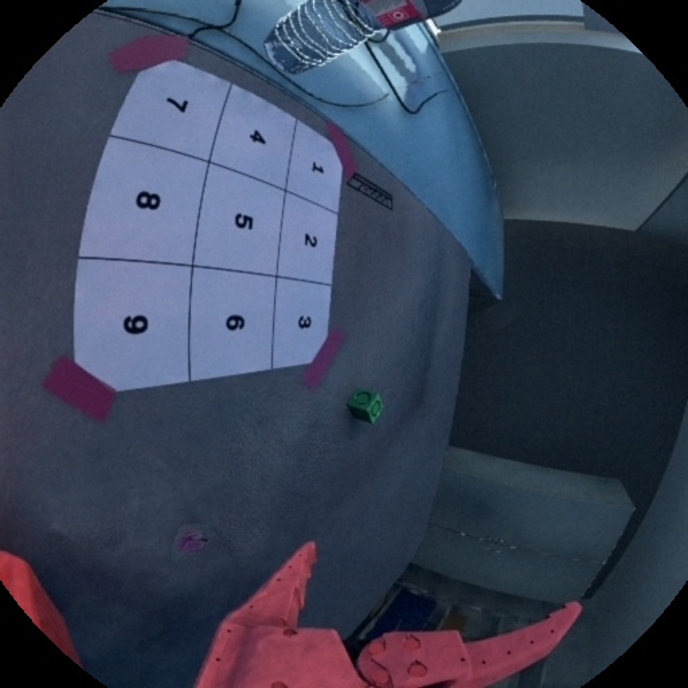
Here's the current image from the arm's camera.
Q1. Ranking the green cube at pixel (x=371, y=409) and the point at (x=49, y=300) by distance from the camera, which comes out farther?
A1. the green cube at pixel (x=371, y=409)

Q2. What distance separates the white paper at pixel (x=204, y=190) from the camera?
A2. 125 mm

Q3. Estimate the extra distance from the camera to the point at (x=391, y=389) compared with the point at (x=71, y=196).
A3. 270 mm

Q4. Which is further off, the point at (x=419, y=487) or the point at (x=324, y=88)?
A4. the point at (x=419, y=487)

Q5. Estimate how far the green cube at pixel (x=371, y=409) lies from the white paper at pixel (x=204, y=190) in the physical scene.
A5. 214 mm

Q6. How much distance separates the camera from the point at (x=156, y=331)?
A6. 118 mm

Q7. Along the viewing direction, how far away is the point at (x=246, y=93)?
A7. 125 mm

